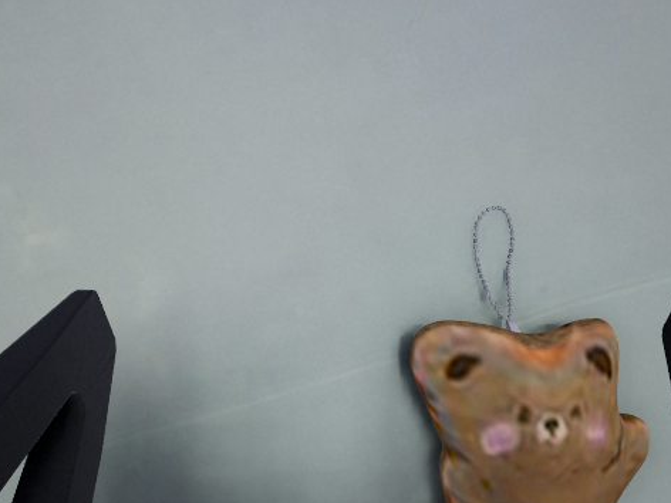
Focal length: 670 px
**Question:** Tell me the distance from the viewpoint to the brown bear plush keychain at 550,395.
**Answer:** Roughly 8.6 inches

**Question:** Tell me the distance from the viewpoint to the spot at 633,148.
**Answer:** Roughly 10.4 inches

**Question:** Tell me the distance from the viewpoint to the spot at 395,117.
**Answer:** Roughly 10.1 inches

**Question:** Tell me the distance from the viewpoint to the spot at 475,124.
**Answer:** Roughly 10.2 inches

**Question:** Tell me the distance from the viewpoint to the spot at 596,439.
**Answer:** Roughly 8.7 inches

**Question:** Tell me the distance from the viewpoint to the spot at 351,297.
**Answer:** Roughly 10.0 inches

